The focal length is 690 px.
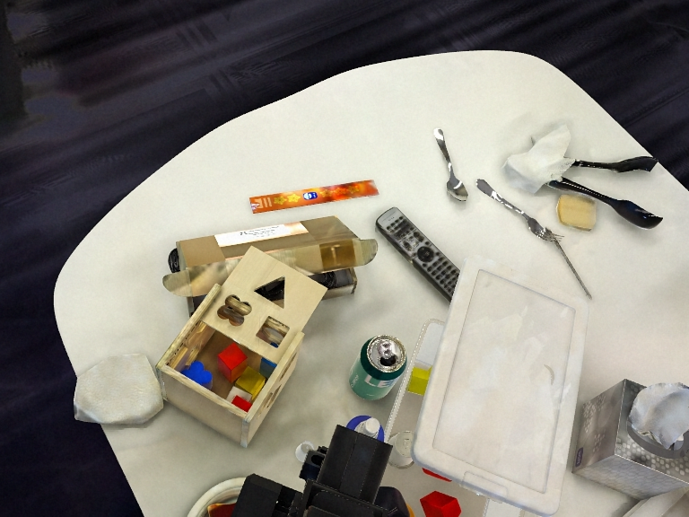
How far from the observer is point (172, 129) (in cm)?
209.9

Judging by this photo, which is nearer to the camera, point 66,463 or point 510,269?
point 510,269

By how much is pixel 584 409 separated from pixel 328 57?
162.2 cm

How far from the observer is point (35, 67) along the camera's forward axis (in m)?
2.124

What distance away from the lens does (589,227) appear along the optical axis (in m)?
1.225

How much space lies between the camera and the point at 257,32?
233.7cm

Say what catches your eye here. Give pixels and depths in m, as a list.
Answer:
- remote [406,240]: 1.138 m
- pale yellow block [571,207]: 1.238 m
- tissue box [646,424]: 0.921 m
- white cloth [139,393]: 0.961 m
- metal fork [495,195]: 1.234 m
- white container lid [479,406]: 0.916 m

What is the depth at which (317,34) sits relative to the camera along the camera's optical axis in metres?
2.376

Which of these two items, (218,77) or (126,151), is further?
(218,77)

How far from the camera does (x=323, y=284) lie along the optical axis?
1053 mm

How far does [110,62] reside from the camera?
7.152 ft

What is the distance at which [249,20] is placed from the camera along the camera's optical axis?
7.734ft

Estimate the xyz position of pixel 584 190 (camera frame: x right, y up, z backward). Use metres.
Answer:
(0.431, 0.122, -1.237)

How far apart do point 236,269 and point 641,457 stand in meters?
0.597

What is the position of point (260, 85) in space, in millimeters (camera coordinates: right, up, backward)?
(-272, 559, -2233)

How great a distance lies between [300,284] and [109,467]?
3.139ft

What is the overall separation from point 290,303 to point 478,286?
0.917ft
